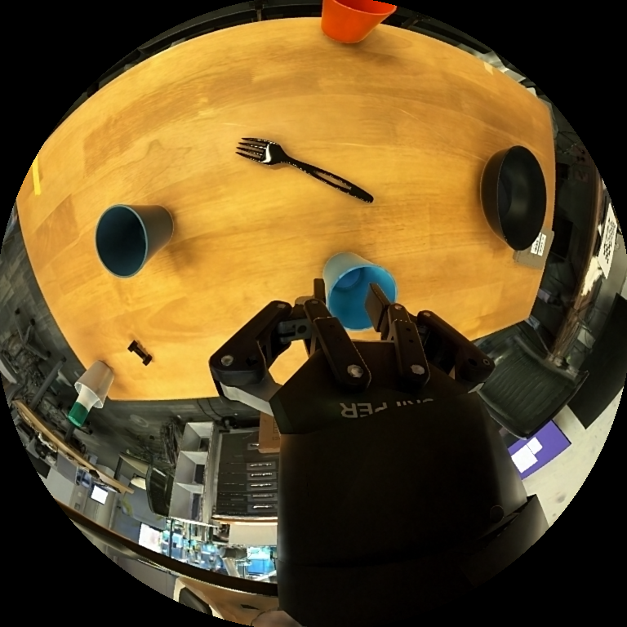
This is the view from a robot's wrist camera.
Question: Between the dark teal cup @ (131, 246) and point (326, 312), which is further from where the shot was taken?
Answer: dark teal cup @ (131, 246)

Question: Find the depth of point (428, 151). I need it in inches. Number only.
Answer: 8

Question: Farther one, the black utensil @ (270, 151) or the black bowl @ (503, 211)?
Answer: black bowl

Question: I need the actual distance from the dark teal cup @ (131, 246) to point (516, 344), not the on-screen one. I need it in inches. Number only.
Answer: 53

